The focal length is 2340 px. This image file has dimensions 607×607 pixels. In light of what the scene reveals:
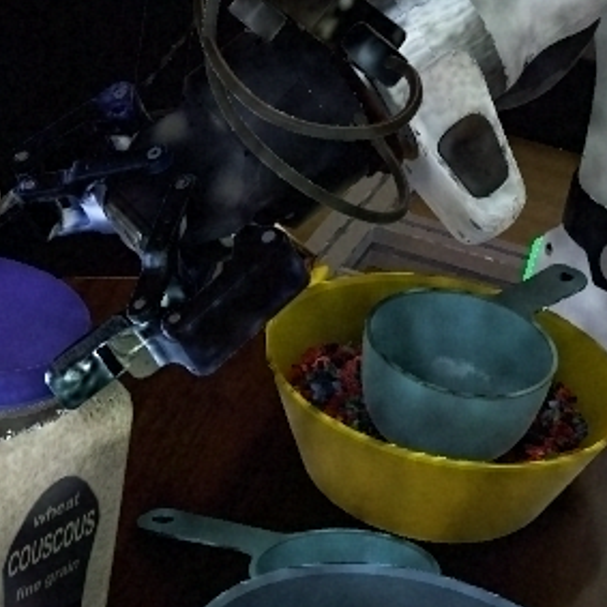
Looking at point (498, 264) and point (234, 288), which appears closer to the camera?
point (234, 288)

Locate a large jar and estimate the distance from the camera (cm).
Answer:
(13, 524), 88.7 cm

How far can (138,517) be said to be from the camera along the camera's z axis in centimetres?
107.1

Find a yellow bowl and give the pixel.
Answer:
(590, 374)

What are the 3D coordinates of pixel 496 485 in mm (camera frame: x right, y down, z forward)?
(86, 82, 1045)

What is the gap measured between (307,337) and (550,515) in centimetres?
14.6

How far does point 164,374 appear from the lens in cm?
118.6

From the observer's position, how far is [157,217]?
35.29 inches

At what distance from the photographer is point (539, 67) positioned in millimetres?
1038

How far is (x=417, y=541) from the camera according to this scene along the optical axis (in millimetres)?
1091

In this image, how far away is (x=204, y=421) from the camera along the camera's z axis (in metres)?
1.153

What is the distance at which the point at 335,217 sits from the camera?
1.833 metres

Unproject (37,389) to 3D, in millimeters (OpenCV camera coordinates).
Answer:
(-100, 32, 875)

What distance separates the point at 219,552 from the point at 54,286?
189mm

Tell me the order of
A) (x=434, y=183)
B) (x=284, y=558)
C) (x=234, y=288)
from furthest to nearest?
(x=284, y=558) > (x=434, y=183) > (x=234, y=288)

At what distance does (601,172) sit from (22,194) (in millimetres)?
707

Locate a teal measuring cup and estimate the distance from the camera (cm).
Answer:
(485,348), 113.4 cm

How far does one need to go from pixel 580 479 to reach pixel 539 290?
3.82 inches

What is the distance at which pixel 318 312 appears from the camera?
1.153 metres

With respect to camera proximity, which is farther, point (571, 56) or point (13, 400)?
point (571, 56)
